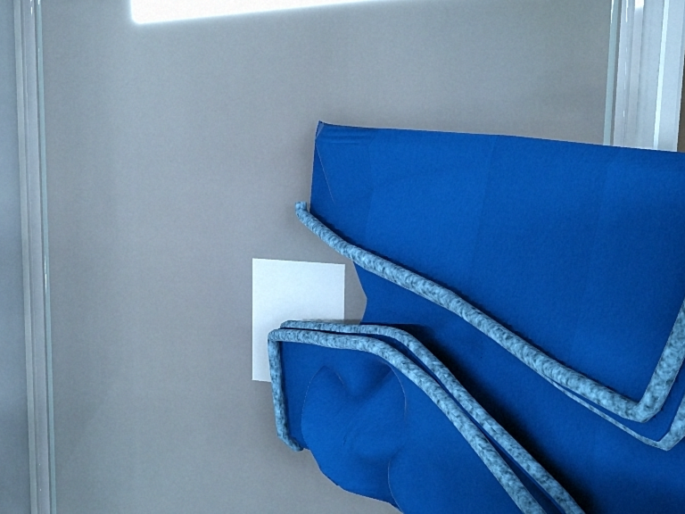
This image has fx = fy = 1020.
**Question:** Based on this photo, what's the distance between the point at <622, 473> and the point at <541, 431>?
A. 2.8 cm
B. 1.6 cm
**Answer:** A.

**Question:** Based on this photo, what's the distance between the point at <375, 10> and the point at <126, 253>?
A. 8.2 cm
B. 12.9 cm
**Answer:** B.

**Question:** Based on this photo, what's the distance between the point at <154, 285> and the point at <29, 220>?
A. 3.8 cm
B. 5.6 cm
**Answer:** B.

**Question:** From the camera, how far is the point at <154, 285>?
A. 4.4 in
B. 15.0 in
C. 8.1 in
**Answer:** B.

